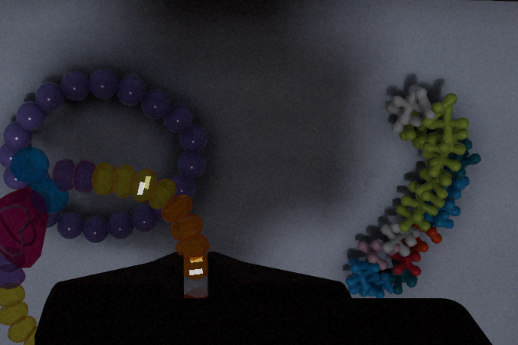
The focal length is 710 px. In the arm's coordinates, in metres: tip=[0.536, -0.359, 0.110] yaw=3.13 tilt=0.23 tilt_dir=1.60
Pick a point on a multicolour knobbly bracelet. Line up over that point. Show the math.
Multicolour knobbly bracelet: at (406, 119)
Spot straight below the gripper: (192, 172)
Error right in the image ≈ 0.070 m
Error up in the image ≈ 0.020 m
Image right, in the arm's axes = (cos(yaw), sin(yaw)) = (cos(3.13), sin(3.13)) = (-1.000, 0.012)
Image up, in the arm's axes = (-sin(yaw), cos(yaw)) = (-0.012, -1.000)
Move = error right × image right + error up × image up = 0.070 × (-1.000, 0.012) + 0.020 × (-0.012, -1.000) = (-0.070, -0.019) m
New position = tip + move = (0.536, -0.359) + (-0.070, -0.019) = (0.466, -0.378) m
Length of the move = √((-0.070)² + (-0.019)²) = 0.073 m
Lined up already (within 0.02 m)? 0.073 ≥ 0.02, so no
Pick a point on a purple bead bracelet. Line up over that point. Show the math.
Purple bead bracelet: at (24, 134)
Spot straight below the gripper: (192, 172)
Error right in the image ≈ -0.056 m
Error up in the image ≈ 0.014 m
Image right, in the arm's axes = (cos(yaw), sin(yaw)) = (cos(3.13), sin(3.13)) = (-1.000, 0.012)
Image up, in the arm's axes = (-sin(yaw), cos(yaw)) = (-0.012, -1.000)
Move = error right × image right + error up × image up = -0.056 × (-1.000, 0.012) + 0.014 × (-0.012, -1.000) = (0.056, -0.015) m
New position = tip + move = (0.536, -0.359) + (0.056, -0.015) = (0.592, -0.374) m
Length of the move = √(0.056² + (-0.015)²) = 0.058 m
Lined up already (within 0.02 m)? 0.058 ≥ 0.02, so no
